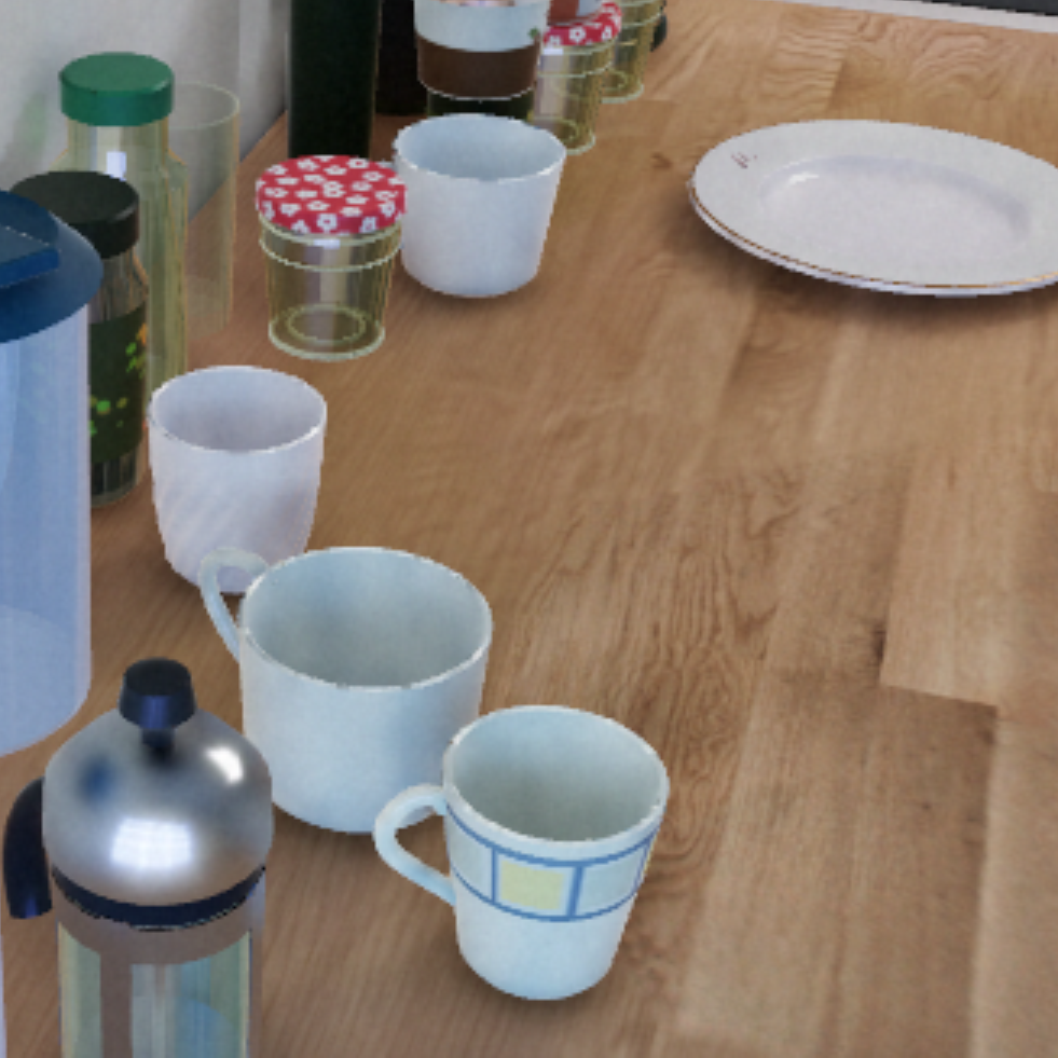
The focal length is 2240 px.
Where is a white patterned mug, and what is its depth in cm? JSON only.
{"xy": [580, 781], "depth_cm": 82.8}
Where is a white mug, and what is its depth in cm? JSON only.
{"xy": [451, 224], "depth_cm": 126.4}
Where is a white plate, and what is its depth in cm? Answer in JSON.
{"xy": [820, 176], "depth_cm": 143.3}
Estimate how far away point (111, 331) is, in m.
1.043
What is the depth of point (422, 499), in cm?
110.5
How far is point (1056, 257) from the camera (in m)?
1.303
